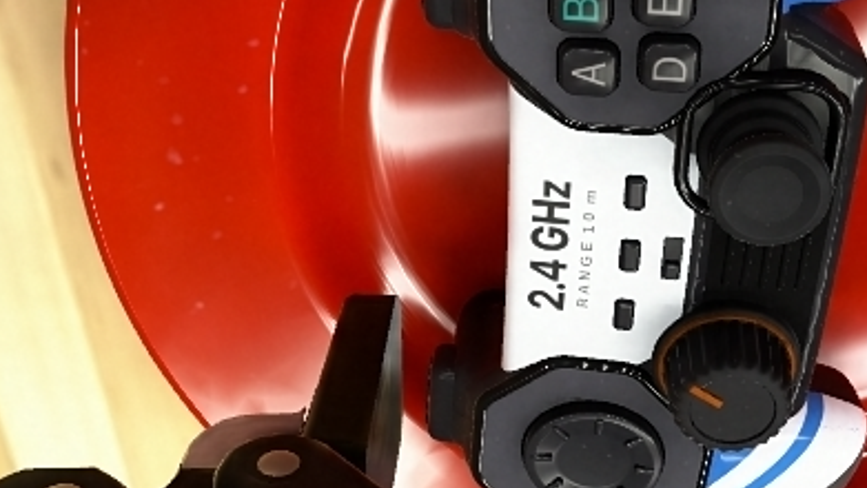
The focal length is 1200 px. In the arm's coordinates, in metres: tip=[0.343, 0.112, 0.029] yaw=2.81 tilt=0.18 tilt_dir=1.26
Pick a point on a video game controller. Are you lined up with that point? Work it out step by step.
Video game controller: at (719, 5)
Spot straight below the gripper: (686, 203)
Error right in the picture ≈ 0.002 m
Error up in the picture ≈ 0.034 m
Picture right, in the arm's axes = (cos(yaw), sin(yaw)) = (cos(2.81), sin(2.81)) = (-0.946, 0.326)
Picture up, in the arm's axes = (-sin(yaw), cos(yaw)) = (-0.326, -0.946)
Move = error right × picture right + error up × picture up = 0.002 × (-0.946, 0.326) + 0.034 × (-0.326, -0.946) = (-0.013, -0.032) m
Goal = tip + move = (0.343, 0.112) + (-0.013, -0.032) = (0.330, 0.080) m
Distance to move = √((-0.013)² + (-0.032)²) = 0.035 m
Lined up (within 0.02 m)? 0.035 ≥ 0.02, so no
